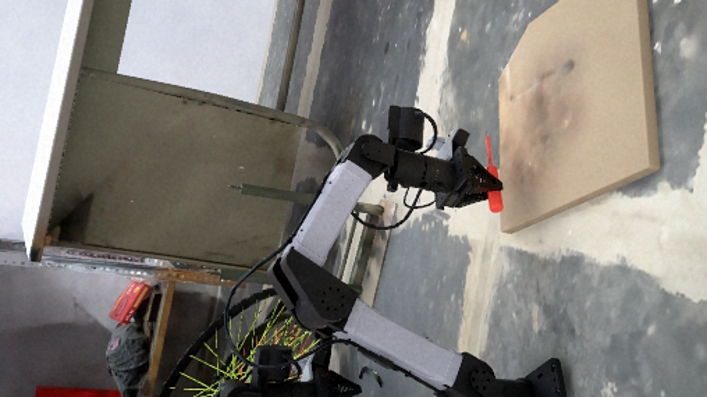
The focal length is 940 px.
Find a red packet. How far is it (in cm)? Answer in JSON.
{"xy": [134, 301], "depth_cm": 300.0}
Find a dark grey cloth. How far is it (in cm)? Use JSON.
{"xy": [130, 355], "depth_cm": 295.5}
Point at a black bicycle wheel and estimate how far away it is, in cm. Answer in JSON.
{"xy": [181, 367], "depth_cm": 250.3}
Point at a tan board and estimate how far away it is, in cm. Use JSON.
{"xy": [589, 124], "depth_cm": 148.1}
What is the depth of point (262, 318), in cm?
291.0
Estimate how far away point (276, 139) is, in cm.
233.9
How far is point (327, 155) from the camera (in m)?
2.650
